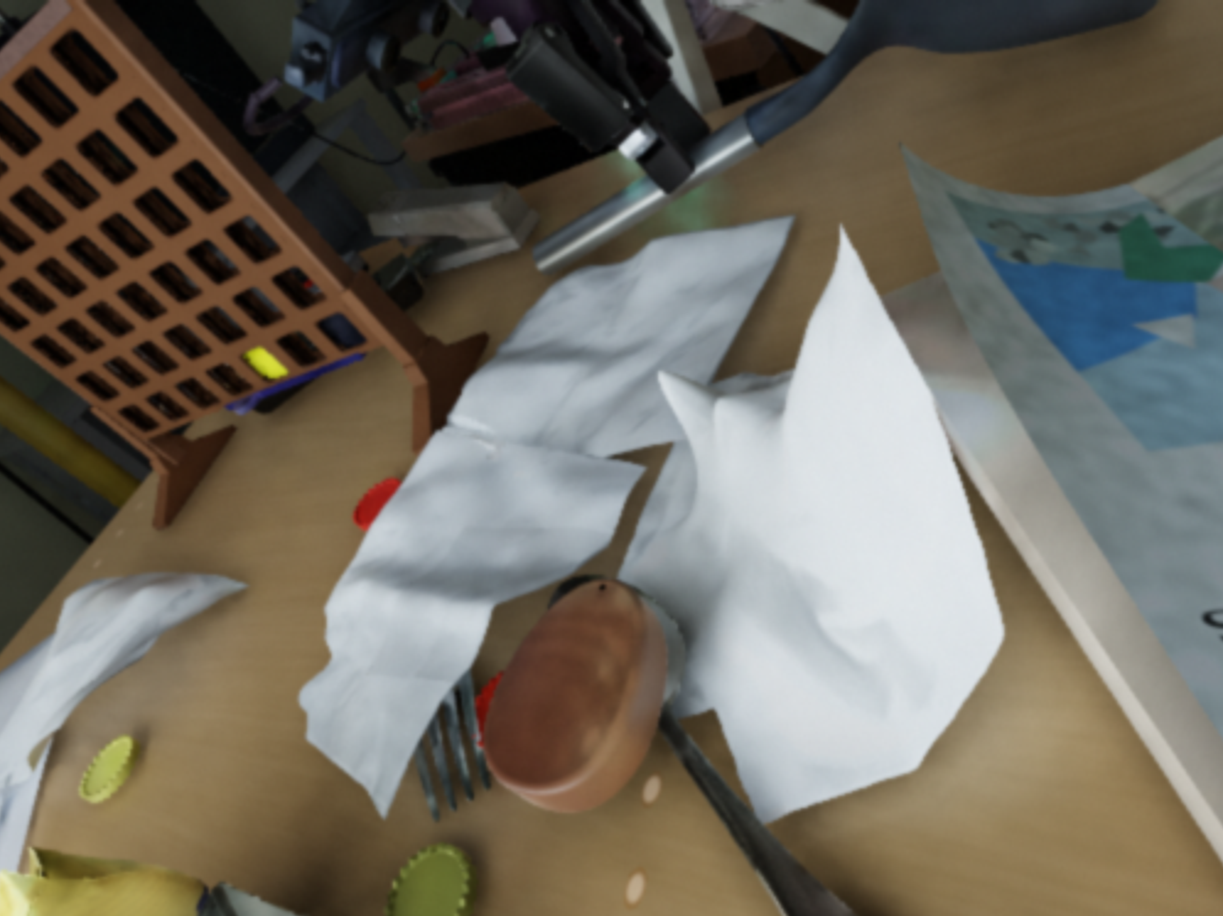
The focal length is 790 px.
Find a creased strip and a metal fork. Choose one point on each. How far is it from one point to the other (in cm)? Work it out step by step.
Creased strip: at (541, 504), depth ≈ 33.3 cm
Metal fork: at (453, 725), depth ≈ 28.4 cm
Difference across the image ≈ 8.3 cm
Depth difference = 33.3 − 28.4 = 4.9 cm
Straight-line distance = √(difference across the image² + depth difference²) = √(8.3² + 4.9²) = 9.6 cm
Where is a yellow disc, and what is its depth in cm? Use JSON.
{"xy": [433, 914], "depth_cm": 24.2}
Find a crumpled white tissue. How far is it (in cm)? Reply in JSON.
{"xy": [882, 597], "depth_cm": 20.6}
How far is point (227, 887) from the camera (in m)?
0.246
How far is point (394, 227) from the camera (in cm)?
60.5
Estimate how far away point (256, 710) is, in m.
0.368
